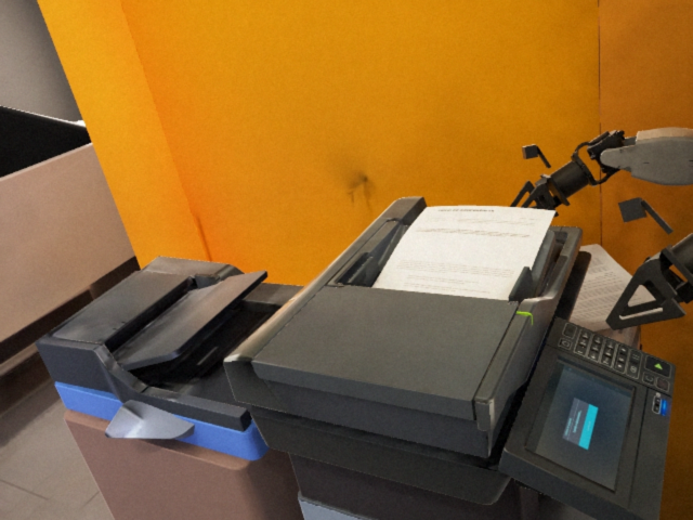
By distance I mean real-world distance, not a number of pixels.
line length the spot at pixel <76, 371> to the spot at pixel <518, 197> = 35 in.
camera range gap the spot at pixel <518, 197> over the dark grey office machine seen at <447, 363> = 25 in.
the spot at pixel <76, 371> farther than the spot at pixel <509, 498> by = 14 in.
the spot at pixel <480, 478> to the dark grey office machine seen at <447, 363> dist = 5 in.
